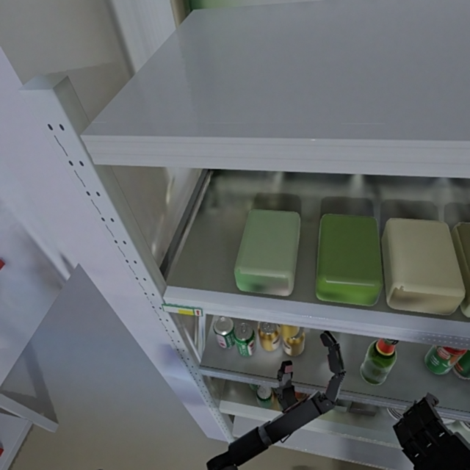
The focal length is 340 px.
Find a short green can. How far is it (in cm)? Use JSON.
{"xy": [244, 333], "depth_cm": 102.1}
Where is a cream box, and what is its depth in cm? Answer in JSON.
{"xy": [426, 243], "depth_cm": 68.9}
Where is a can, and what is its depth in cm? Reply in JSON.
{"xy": [264, 393], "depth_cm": 130.1}
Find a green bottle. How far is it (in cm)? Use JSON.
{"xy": [371, 364], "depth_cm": 90.7}
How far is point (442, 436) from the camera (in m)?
0.642
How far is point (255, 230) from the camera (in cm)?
76.8
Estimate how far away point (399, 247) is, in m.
0.691
